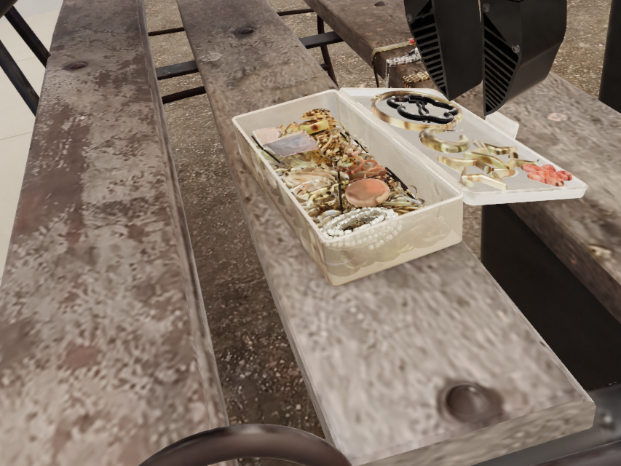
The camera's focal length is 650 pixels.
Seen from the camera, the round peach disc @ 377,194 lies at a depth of 33 cm.
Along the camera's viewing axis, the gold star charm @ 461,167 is 33 cm out.
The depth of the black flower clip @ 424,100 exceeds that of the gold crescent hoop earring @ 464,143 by 7 cm.
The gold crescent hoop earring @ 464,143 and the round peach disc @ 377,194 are 6 cm apart.
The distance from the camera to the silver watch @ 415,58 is 51 cm.
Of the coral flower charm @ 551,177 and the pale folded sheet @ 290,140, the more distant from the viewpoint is the pale folded sheet.
